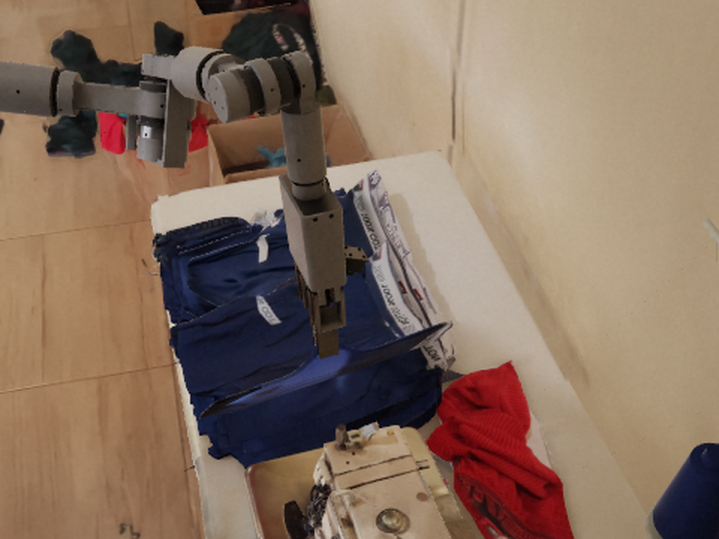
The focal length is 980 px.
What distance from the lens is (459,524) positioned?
110.8cm

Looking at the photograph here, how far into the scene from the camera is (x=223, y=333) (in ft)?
4.587

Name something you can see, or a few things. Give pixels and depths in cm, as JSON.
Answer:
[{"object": "navy blue shorts", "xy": [264, 337], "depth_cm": 138.0}, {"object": "navy thread cone", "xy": [682, 512], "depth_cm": 98.3}, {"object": "red ribbed garment", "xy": [471, 418], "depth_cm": 130.2}]

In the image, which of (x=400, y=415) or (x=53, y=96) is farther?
(x=400, y=415)

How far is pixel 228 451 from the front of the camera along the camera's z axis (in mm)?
1280

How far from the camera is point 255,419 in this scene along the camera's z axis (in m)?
1.298

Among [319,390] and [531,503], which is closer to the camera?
[531,503]

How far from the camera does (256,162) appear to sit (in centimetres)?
271.7

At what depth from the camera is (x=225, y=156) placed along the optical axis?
2.652 metres

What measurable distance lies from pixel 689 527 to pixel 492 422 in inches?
13.86

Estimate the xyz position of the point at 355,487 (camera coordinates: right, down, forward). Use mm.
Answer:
(-4, 227, 1014)

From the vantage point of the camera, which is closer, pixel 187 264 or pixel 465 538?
pixel 465 538

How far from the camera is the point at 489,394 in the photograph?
1336 millimetres

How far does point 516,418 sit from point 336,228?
47.2 cm

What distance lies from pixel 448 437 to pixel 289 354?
24.2cm

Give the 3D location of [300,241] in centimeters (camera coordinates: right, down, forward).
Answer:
(-6.1, -2.9, 100.7)

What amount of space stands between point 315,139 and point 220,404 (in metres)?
0.345

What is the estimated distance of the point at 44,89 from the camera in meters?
1.133
